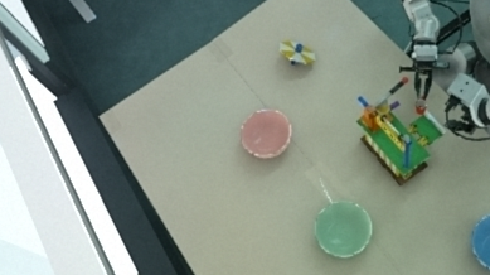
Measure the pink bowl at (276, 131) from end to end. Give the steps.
Actual size ~ 12.9 cm
Endpoints: (240, 133), (290, 133)
Apparent size = 290 - 240 = 50 px
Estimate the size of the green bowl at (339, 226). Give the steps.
Actual size ~ 12.9 cm
Endpoints: (343, 200), (343, 257)
Apparent size = 257 - 200 = 57 px
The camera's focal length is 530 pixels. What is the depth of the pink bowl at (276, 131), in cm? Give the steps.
Distance from the camera = focal length * actual size / apparent size = 530 * 12.9 / 50 = 136.7 cm
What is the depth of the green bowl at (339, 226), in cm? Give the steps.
Distance from the camera = focal length * actual size / apparent size = 530 * 12.9 / 57 = 119.9 cm
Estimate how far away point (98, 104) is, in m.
2.47
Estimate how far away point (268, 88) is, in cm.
148.0
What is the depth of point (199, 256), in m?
1.29
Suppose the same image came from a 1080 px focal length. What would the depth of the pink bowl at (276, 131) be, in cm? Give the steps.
Distance from the camera = focal length * actual size / apparent size = 1080 * 12.9 / 50 = 278.6 cm
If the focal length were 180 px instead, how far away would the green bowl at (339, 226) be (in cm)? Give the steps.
Distance from the camera = focal length * actual size / apparent size = 180 * 12.9 / 57 = 40.7 cm
